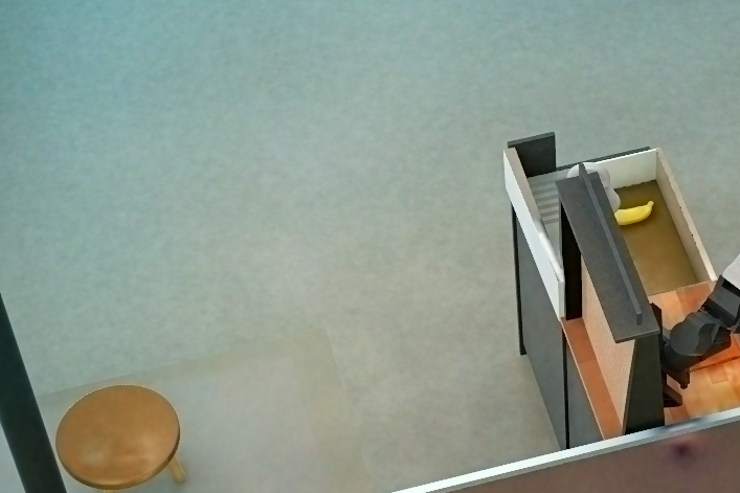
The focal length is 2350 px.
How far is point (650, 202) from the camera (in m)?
4.560
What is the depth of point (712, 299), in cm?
401.7
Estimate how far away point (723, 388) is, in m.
4.195
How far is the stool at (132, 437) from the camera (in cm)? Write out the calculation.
Physical span ≈ 23.9 cm
Edge pixels: (77, 481), (172, 407)
Apparent span = √((172 - 77)² + (481 - 407)²) = 120 px
Depth = focal length · physical span / apparent span = 2350 · 23.9 / 120 = 468.0 cm
